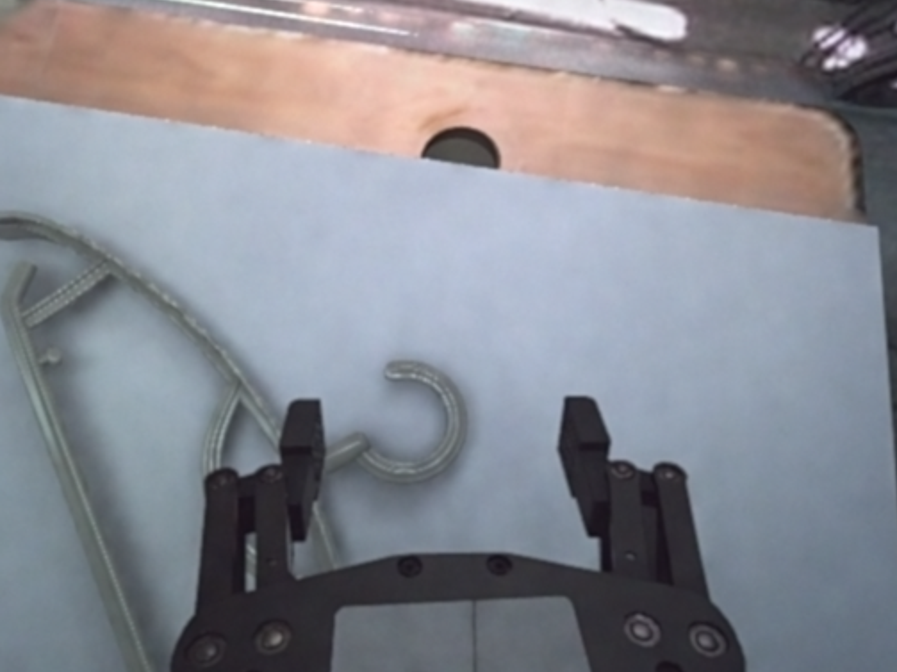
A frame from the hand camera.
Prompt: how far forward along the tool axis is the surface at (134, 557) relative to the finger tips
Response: approximately 0.082 m

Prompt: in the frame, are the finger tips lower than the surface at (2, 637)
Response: no

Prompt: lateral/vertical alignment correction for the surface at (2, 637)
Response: 0.199 m to the left, then 0.164 m down

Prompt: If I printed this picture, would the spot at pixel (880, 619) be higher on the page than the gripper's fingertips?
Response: no

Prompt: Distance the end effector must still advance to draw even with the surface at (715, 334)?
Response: approximately 0.165 m

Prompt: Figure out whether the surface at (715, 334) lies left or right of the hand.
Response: right

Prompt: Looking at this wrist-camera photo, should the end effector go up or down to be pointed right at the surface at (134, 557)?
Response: down

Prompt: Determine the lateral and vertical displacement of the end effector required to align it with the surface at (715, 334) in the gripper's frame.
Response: 0.156 m to the right, then 0.073 m down

